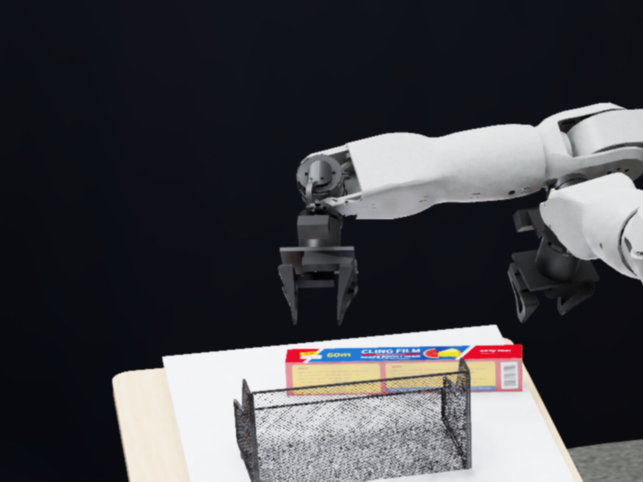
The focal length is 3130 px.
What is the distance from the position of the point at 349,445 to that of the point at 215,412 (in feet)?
0.82

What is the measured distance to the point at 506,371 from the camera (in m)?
4.47

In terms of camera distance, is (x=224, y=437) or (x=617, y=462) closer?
(x=224, y=437)

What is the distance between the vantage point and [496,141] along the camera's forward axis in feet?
14.46

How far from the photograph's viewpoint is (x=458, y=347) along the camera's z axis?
451.2cm

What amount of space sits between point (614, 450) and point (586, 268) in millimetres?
1699

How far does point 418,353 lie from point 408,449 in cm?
24.6

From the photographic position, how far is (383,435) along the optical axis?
170.62 inches

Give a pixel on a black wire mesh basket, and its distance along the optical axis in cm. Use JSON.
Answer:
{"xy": [251, 458], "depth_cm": 420.4}

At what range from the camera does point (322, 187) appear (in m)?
4.34

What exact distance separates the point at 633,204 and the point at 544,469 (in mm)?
575

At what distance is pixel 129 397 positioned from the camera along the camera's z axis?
15.034 feet

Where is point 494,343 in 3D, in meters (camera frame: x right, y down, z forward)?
(0.258, 0.153, 4.659)

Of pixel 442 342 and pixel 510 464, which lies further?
pixel 442 342

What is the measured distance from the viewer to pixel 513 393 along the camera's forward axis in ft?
14.70

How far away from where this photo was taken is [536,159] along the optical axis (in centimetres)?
441.6

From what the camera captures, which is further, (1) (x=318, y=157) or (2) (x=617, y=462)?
(2) (x=617, y=462)

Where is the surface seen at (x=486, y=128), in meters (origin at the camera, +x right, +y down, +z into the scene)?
(0.233, -0.160, 4.434)
